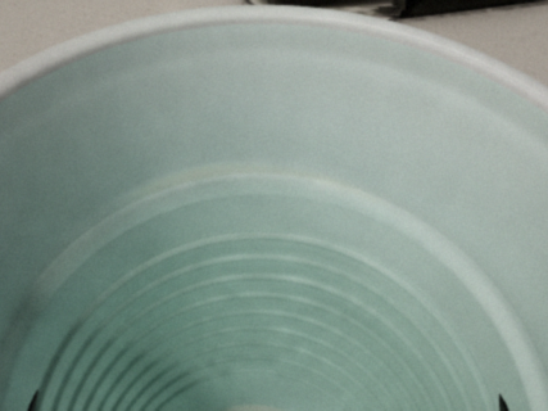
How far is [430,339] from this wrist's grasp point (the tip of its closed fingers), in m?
0.03

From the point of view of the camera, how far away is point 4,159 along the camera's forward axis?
0.08 metres

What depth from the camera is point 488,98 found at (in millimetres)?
87

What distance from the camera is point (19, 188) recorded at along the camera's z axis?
85 mm

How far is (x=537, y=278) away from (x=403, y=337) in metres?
0.04

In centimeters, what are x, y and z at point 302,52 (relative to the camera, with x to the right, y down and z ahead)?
(0.4, -2.3, 9.5)

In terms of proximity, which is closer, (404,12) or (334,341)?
(334,341)

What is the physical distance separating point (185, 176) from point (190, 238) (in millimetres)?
14

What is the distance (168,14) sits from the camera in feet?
0.29

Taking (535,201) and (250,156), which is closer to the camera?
(535,201)

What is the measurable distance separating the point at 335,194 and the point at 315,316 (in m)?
0.04

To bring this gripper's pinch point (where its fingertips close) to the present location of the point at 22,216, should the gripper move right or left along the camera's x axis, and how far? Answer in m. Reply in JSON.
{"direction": "left", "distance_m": 0.034}

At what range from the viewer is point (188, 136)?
4.03 inches

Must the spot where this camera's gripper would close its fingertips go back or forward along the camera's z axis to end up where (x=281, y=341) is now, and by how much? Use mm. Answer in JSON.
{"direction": "forward", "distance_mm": 23}

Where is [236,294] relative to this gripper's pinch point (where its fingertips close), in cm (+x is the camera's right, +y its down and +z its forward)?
(-0.6, -0.6, 1.1)

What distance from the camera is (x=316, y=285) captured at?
12.8 cm

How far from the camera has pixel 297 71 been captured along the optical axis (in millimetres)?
97

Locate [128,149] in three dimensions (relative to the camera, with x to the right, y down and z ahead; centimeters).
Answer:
(-2.3, -0.9, 9.8)

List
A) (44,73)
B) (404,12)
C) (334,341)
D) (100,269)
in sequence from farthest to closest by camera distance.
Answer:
1. (404,12)
2. (334,341)
3. (100,269)
4. (44,73)

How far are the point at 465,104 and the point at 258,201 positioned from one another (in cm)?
4.1

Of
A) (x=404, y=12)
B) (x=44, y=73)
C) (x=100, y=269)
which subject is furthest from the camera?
(x=404, y=12)

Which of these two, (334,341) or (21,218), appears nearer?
(21,218)

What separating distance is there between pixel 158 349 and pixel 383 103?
0.07m

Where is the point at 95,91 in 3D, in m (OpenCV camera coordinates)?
(-0.026, -0.016, 0.088)

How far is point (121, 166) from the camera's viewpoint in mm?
99

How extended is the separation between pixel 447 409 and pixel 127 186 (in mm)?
70

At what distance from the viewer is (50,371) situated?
0.10m
